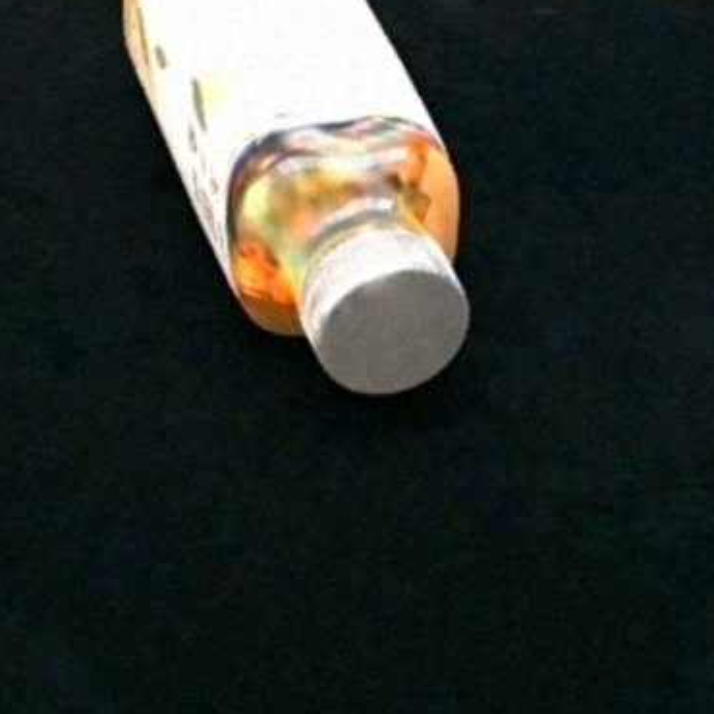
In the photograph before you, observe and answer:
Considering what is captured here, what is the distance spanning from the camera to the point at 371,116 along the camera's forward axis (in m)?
0.838

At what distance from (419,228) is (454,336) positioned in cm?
3.0

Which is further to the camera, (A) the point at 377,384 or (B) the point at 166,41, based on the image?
(B) the point at 166,41

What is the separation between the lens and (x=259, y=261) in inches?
32.82

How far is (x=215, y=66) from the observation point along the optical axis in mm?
862

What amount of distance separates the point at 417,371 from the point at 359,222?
1.62 inches

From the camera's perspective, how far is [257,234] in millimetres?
830

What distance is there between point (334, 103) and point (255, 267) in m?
0.048

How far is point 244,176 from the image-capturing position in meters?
0.831

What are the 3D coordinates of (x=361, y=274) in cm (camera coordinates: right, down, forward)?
(0.1, -2.1, 80.2)

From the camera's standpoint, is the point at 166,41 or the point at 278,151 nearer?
the point at 278,151

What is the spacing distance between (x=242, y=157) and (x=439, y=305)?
0.220ft

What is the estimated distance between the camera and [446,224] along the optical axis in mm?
842

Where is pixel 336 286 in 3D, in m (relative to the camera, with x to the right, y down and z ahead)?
(-0.005, -0.018, 0.805)

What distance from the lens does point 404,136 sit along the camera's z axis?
83.3cm

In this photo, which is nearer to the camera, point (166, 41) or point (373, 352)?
point (373, 352)

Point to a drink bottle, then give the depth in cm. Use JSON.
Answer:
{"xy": [282, 151], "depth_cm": 82.7}

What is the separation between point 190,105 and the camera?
869 millimetres
